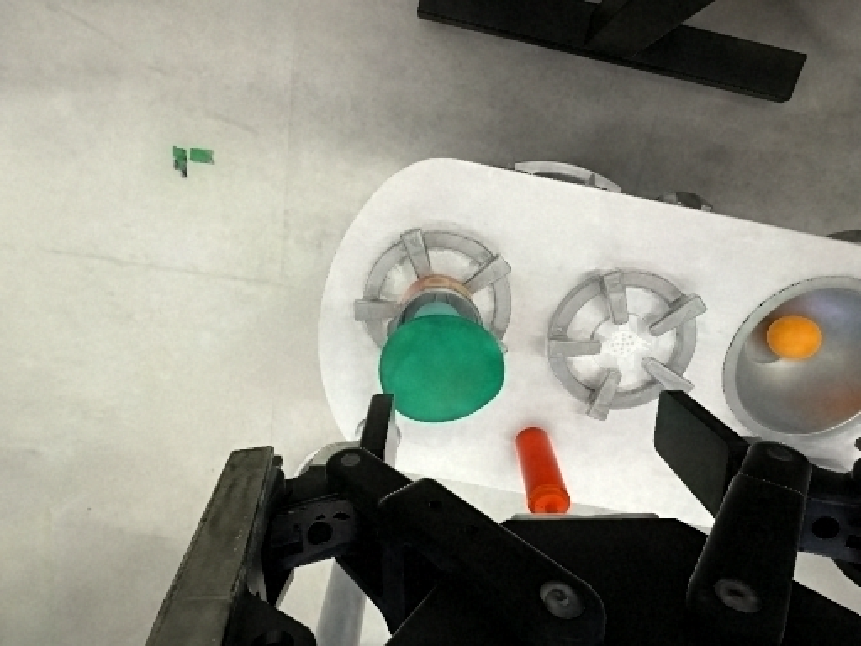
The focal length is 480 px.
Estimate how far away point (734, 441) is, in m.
0.12
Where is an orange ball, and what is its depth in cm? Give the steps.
Position in the image: (797, 328)
Edges: (793, 316), (793, 359)
Size in pixels = 359 - 316 = 43 px
Real size ≈ 4.3 cm
Depth = focal length × real size / size in pixels = 480 × 4.3 / 43 = 48.0 cm
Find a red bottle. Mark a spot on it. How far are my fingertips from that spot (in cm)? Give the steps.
Where the fingertips would meet: at (516, 401), depth ≈ 17.0 cm
Red bottle: at (542, 475), depth ≈ 39.3 cm
Ahead = object depth - fingertip depth = 39.3 - 17.0 = 22.3 cm
Right of the fingertips ≈ 6.2 cm
Down from the fingertips ≈ 9.8 cm
Distance = √(ahead² + right² + down²) = √(22.3² + 6.2² + 9.8²) = 25.1 cm
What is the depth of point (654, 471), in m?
0.48
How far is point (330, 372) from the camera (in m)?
0.45
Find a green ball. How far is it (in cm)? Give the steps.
Position in the image: (417, 360)
Edges: (378, 368), (506, 368)
Size in pixels = 506 - 378 = 128 px
Real size ≈ 6.9 cm
Depth = focal length × real size / size in pixels = 480 × 6.9 / 128 = 25.9 cm
